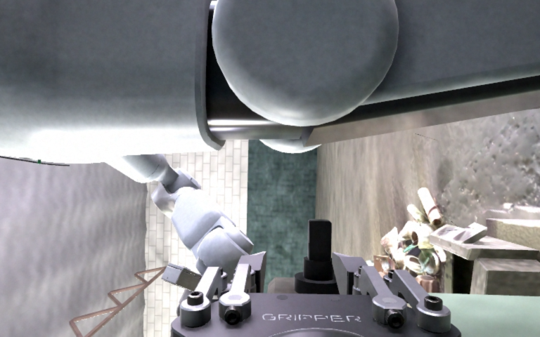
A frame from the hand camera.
Prompt: Looking at this frame, how far are the fingertips from the spot at pixel <317, 272> in cm? Tell me briefly.
Response: Around 3.9 cm, I'd say.

Prompt: Looking at this frame, how far are the fingertips from the spot at pixel <112, 29> in cm? Tell me briefly.
Response: Around 24.5 cm, I'd say.

Prompt: Looking at this frame, how far are the fingertips from the spot at pixel <465, 97> in cm? Tell me briefly.
Response: Around 20.6 cm, I'd say.

